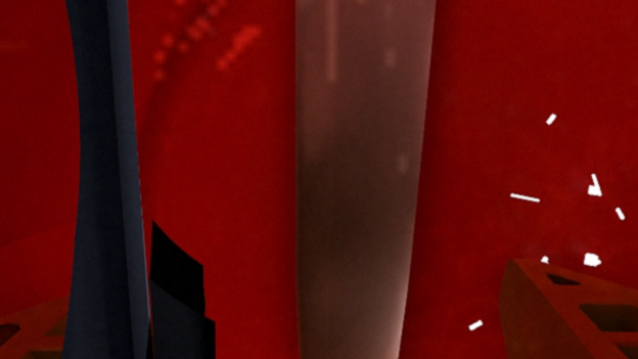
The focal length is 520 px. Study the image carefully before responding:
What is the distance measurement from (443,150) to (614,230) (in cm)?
4.8

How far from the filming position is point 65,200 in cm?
12.7

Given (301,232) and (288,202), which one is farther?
(288,202)

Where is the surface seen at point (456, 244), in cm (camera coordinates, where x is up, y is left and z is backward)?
(-1.7, -3.7, -13.7)

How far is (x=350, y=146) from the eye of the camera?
10.5 cm

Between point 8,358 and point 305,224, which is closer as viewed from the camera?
point 8,358

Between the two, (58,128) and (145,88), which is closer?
(58,128)

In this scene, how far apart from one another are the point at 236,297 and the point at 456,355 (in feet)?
0.212

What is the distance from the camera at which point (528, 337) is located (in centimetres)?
9.4

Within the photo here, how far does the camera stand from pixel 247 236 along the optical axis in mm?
146

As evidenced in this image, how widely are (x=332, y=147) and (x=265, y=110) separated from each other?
0.038 metres

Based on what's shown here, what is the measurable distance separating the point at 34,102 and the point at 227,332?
0.272 ft

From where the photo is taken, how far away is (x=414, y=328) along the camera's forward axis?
0.144 meters

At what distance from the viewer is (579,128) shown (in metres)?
0.125

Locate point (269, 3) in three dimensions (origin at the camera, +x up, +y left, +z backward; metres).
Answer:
(0.044, 0.012, -0.131)

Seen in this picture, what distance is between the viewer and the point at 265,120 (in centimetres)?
13.8

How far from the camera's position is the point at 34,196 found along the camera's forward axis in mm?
117

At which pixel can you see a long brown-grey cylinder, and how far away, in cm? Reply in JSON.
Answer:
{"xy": [350, 122], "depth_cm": 10.4}
